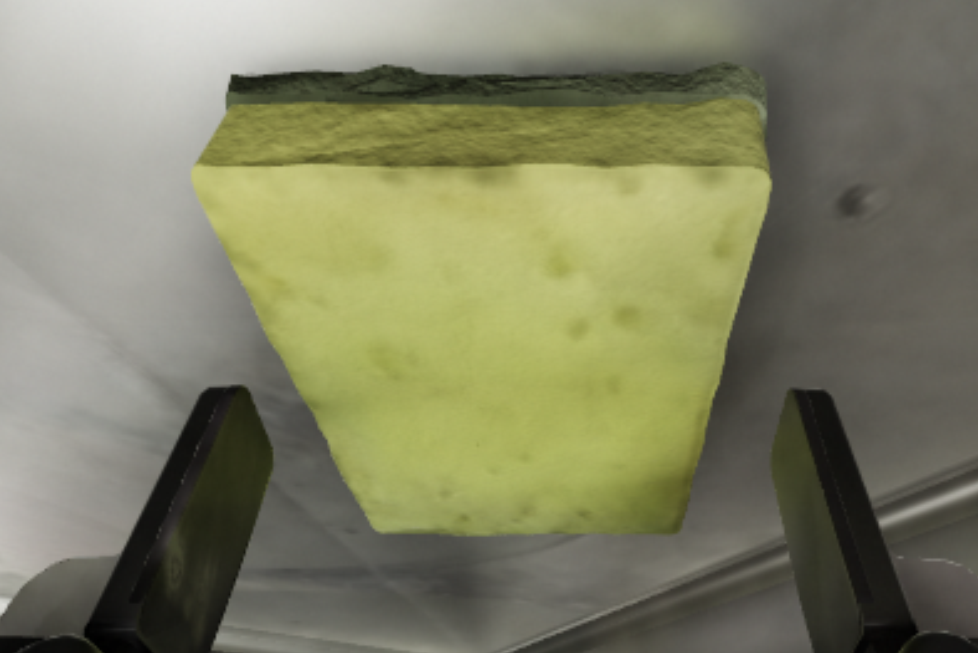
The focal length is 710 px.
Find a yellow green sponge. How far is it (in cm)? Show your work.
Location: (532, 316)
Endpoints: (250, 302), (739, 298)
Apparent size = sqrt((739 - 250)^2 + (302 - 298)^2) = 489 px
Physical size: about 6.9 cm
Depth = focal length * physical size / apparent size = 710 * 6.9 / 489 = 10.0 cm
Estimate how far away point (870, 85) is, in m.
0.09
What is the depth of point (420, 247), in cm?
9.2
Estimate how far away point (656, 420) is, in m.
0.12
